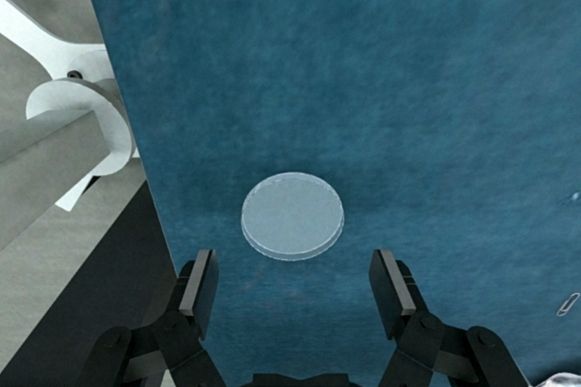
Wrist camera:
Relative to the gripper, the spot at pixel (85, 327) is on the left.
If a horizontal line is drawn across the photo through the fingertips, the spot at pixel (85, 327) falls below it.
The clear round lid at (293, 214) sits 18 cm from the camera.
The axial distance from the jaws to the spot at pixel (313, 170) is 3 cm.
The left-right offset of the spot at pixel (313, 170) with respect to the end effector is 1 cm to the right.
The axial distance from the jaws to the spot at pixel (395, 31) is 4 cm.
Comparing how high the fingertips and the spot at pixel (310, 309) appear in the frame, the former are higher.
